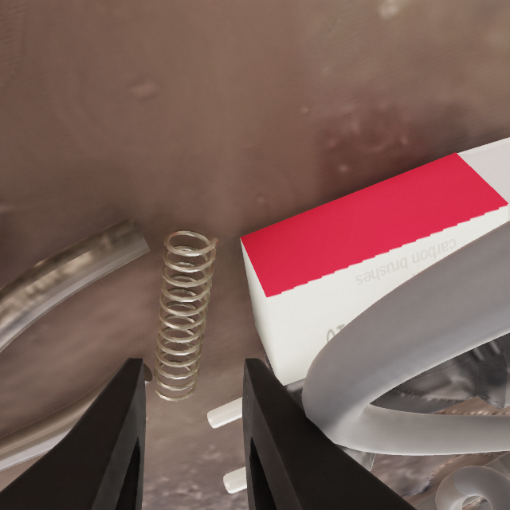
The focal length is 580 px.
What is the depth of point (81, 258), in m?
0.109
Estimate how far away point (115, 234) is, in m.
0.110
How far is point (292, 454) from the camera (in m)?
0.074
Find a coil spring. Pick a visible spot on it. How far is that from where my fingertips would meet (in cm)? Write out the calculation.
Where the fingertips would meet: at (193, 382), depth: about 11.5 cm
Coil spring: at (198, 347), depth: about 13.0 cm
Forward = object depth - fingertip depth = 13.0 - 11.5 = 1.5 cm
Right of the fingertips: about 0.1 cm
Down from the fingertips: about -0.5 cm
Distance = sqrt(forward^2 + right^2 + down^2) = sqrt(1.5^2 + 0.1^2 + (-0.5)^2) = 1.6 cm
